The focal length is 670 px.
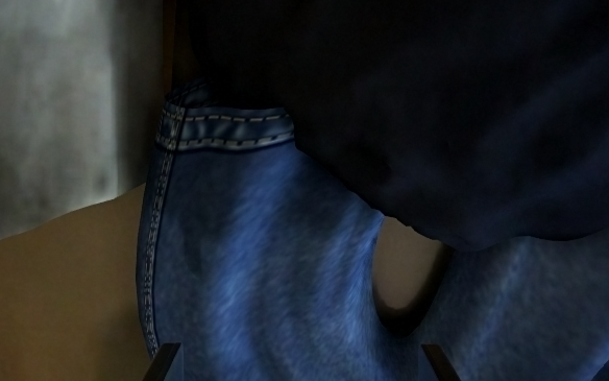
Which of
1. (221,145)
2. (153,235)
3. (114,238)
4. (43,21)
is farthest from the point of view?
(114,238)

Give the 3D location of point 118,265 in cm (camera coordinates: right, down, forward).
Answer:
(-8.1, 3.3, 29.1)

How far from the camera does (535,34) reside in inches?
6.96

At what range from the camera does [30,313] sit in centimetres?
30.1

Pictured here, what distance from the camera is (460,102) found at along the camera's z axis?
0.615ft

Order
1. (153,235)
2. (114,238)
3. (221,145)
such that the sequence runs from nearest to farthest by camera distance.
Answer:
(221,145) → (153,235) → (114,238)

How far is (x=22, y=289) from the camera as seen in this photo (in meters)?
0.30

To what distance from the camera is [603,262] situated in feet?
0.74

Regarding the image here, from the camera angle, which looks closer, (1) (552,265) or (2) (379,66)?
(2) (379,66)

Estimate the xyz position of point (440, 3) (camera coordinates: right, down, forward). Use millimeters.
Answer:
(36, -49, 176)

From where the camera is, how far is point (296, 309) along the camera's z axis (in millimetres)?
246

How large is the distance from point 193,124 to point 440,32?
0.282 feet

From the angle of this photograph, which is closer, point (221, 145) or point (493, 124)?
point (493, 124)

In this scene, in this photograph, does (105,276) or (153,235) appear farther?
(105,276)

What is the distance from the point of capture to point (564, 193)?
0.21 metres

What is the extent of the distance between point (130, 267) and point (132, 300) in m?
0.02

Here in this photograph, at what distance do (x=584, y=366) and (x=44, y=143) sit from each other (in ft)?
0.63

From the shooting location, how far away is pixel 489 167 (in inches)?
7.63

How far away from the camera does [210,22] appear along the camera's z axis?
0.23 m

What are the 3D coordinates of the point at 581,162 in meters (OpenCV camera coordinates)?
(0.080, -0.008, 0.194)

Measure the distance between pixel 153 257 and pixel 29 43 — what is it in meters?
0.10

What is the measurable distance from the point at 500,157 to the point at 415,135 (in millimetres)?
25

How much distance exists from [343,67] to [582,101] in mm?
68
